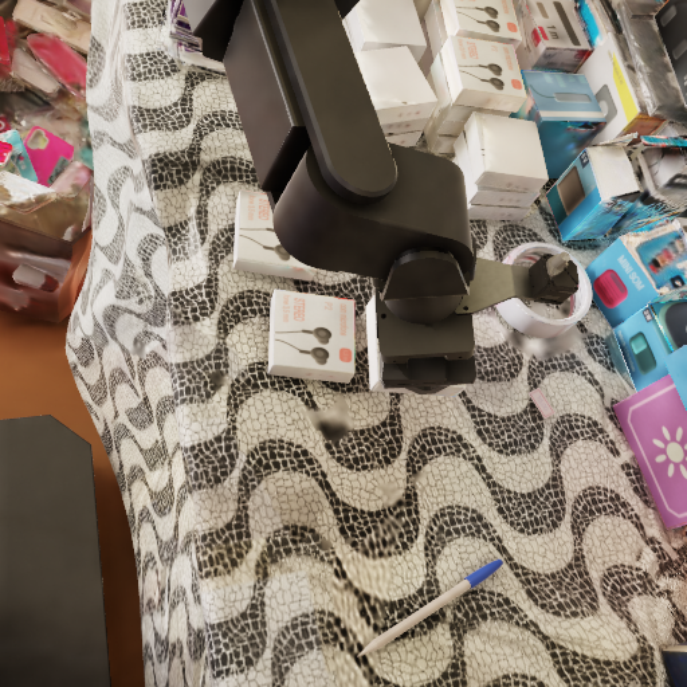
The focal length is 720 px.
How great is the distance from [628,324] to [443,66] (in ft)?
1.08

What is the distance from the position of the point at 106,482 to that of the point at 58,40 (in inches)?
35.64

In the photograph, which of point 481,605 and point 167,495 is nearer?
point 481,605

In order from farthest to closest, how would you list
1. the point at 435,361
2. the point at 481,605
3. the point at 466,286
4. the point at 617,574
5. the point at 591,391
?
the point at 591,391, the point at 617,574, the point at 481,605, the point at 435,361, the point at 466,286

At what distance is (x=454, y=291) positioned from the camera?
0.44 meters

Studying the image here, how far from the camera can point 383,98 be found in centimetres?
71.0

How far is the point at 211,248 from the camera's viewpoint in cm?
67.6

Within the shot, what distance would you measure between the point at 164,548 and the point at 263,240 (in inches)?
24.50

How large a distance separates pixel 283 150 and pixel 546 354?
426 mm

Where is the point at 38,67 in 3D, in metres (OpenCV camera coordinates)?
(-0.611, -0.552, 1.442)

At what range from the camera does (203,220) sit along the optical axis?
0.68 meters

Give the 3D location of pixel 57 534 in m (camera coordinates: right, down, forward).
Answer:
(-0.457, 0.305, 1.150)

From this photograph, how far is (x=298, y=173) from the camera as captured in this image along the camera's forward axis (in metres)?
0.39

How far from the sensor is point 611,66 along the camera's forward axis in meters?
0.76

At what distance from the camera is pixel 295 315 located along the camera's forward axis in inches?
25.17

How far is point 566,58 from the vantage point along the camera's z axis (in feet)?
2.62

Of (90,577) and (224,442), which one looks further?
(90,577)
